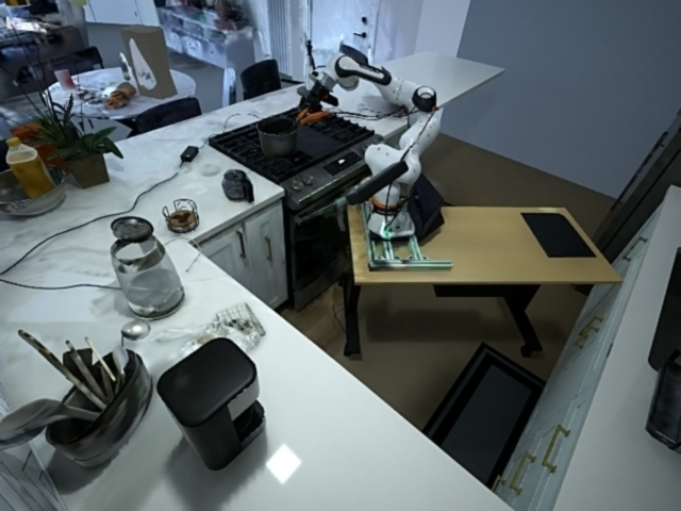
the glass electric kettle near [148, 297] distance from viewpoint:
1.0 m.
range offset the griddle plate near [306, 136] behind the oil bottle near [22, 158]:
0.7 m.
the kitchen utensil near [86, 375] depth estimate:
0.8 m.
the large dark pot near [273, 145] vs the surface at [428, 466] closest:
The surface at [428, 466].
